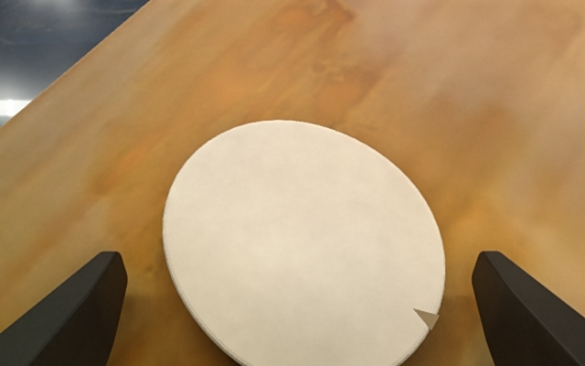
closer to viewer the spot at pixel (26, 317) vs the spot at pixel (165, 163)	the spot at pixel (26, 317)
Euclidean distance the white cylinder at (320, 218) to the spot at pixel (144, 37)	87 millimeters
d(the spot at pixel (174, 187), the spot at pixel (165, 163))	26 millimeters
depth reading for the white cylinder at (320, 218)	98 millimeters
